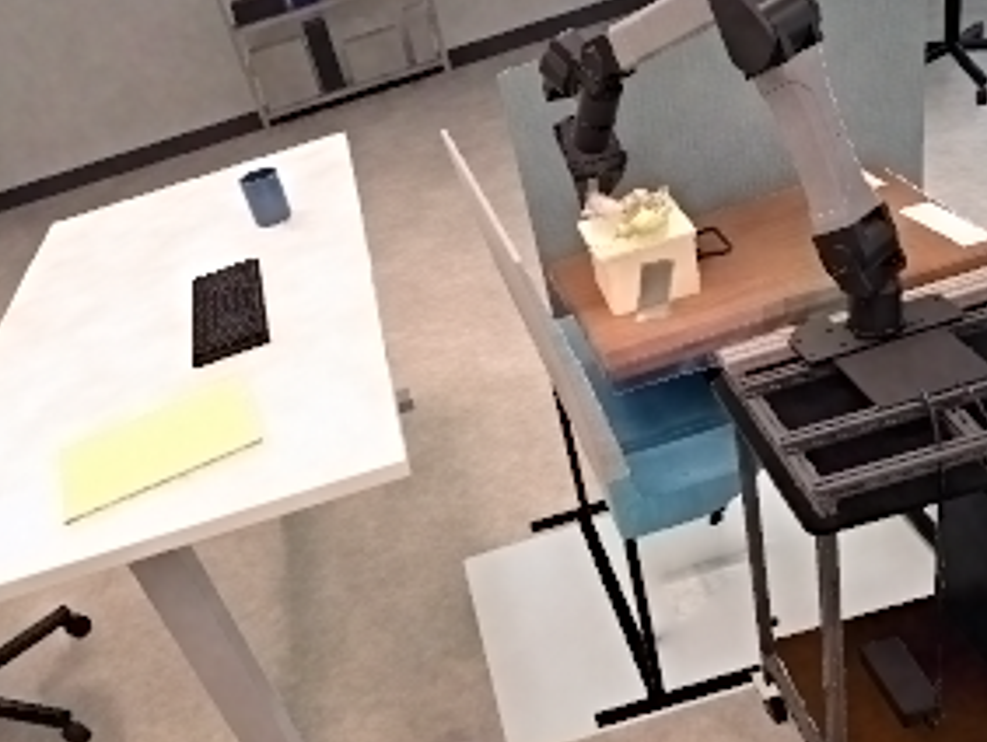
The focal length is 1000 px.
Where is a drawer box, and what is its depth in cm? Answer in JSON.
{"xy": [656, 274], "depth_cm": 148.3}
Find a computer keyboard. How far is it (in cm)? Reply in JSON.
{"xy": [215, 334], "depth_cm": 164.6}
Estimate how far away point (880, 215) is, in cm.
117.6
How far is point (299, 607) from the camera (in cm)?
223.3
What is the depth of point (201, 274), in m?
1.925
